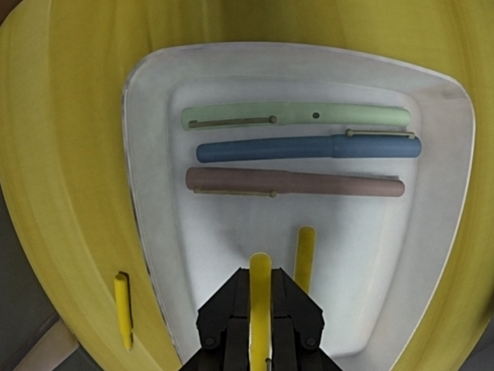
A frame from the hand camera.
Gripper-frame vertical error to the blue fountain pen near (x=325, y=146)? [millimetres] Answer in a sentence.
The up/down move of the end effector in its own frame that lines it up with the blue fountain pen near (x=325, y=146) is 79 millimetres up.
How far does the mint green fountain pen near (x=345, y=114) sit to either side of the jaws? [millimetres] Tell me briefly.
For the mint green fountain pen near (x=345, y=114): 48 millimetres right.
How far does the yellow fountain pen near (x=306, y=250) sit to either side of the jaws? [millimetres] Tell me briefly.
For the yellow fountain pen near (x=306, y=250): 30 millimetres right.
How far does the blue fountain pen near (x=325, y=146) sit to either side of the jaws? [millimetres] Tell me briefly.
For the blue fountain pen near (x=325, y=146): 36 millimetres right.
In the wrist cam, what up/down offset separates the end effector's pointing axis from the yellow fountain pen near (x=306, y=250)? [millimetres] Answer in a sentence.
Go 12 millimetres up.
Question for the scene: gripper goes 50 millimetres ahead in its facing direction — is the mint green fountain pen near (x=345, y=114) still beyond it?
no
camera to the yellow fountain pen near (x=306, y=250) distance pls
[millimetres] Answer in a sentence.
It's 147 millimetres away.
